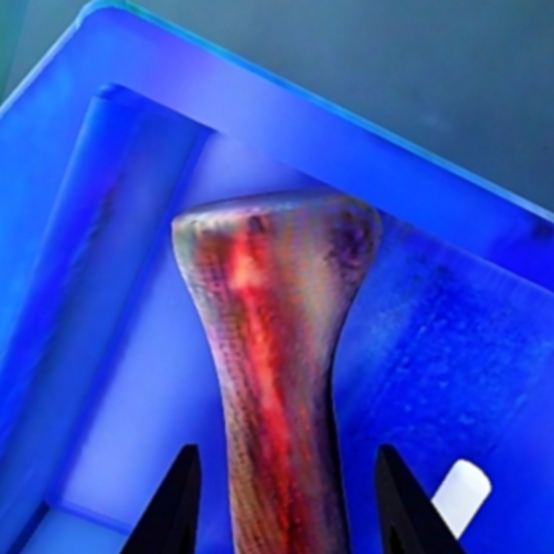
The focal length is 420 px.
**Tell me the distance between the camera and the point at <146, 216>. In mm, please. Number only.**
92

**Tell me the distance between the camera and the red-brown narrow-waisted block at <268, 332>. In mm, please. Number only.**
103

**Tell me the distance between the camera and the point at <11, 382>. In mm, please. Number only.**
65

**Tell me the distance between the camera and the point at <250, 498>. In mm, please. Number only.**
118

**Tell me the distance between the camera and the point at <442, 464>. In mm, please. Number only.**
139

